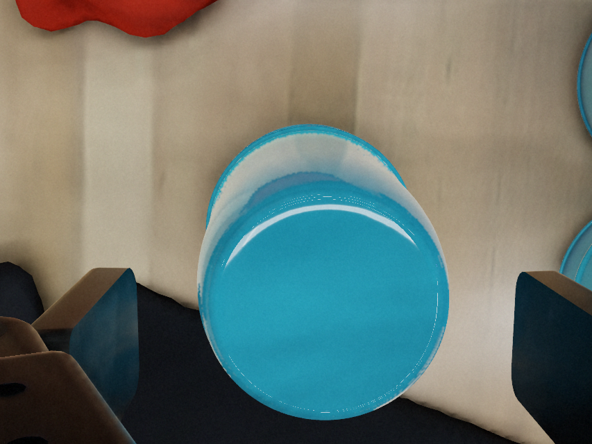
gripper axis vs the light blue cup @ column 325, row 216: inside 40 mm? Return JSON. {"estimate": true}
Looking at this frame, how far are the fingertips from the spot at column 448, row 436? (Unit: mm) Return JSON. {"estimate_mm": 177}
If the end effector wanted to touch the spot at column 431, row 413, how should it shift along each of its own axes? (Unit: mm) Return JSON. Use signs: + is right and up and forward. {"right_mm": 52, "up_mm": -85, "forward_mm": 147}
